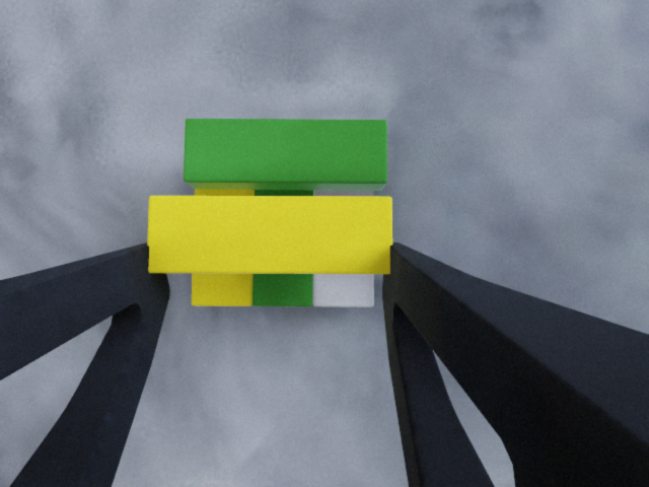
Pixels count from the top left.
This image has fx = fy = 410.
**Question:** When you look at this picture and think about how far things are from the camera, which would you say is nearer, the yellow block at (220, 223) or the spot at pixel (565, 62)?
A) the spot at pixel (565, 62)
B) the yellow block at (220, 223)
**Answer:** B

**Question:** Please tell me whether the green block at (340, 151) or the spot at pixel (473, 90) is farther from the camera.
A) the spot at pixel (473, 90)
B) the green block at (340, 151)
**Answer:** A

**Question:** Which is closest to the camera between the spot at pixel (614, 412) and the spot at pixel (625, 42)?
A) the spot at pixel (625, 42)
B) the spot at pixel (614, 412)
**Answer:** B

